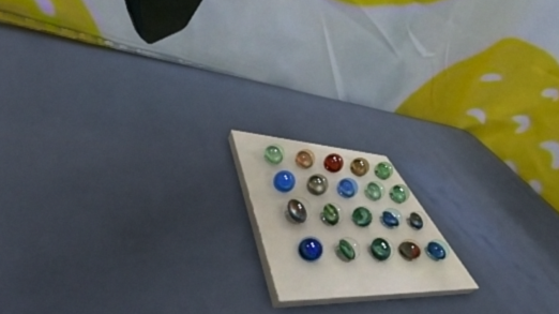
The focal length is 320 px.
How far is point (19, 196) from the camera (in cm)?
14.1
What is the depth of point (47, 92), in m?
0.191
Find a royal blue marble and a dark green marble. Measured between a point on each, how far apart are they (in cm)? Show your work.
Royal blue marble: pixel (308, 252), depth: about 16.0 cm
Dark green marble: pixel (346, 247), depth: about 17.1 cm
Offset across the image: about 2.2 cm
Depth offset = 17.1 - 16.0 = 1.1 cm
Straight-line distance = sqrt(offset across the image^2 + depth offset^2) = sqrt(2.2^2 + 1.1^2) = 2.5 cm
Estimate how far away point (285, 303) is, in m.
0.148
